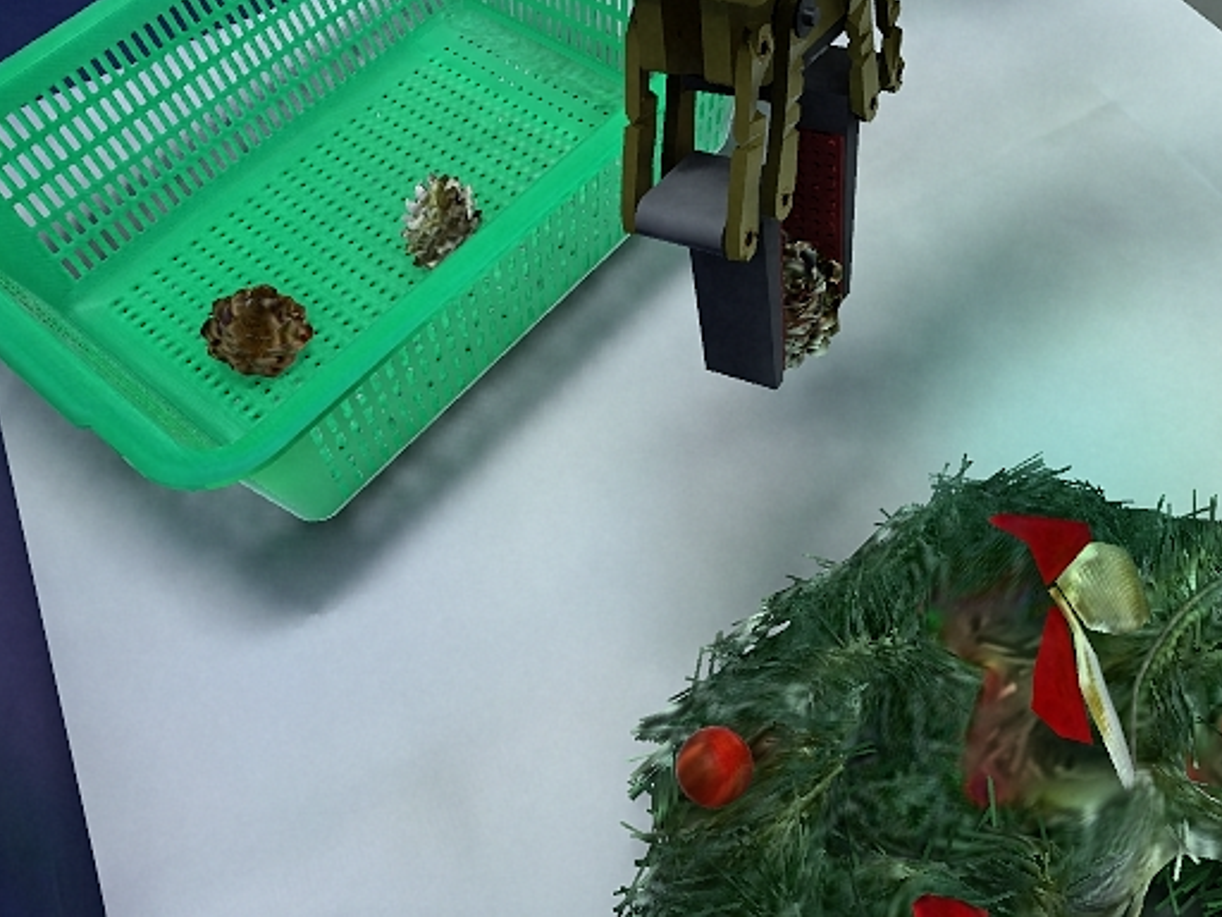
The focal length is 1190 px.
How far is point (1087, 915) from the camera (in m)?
0.34
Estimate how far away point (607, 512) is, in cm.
48.9
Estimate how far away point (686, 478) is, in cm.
49.6
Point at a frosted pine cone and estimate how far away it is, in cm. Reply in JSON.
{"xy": [447, 230], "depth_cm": 55.6}
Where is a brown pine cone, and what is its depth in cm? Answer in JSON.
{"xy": [247, 342], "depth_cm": 52.8}
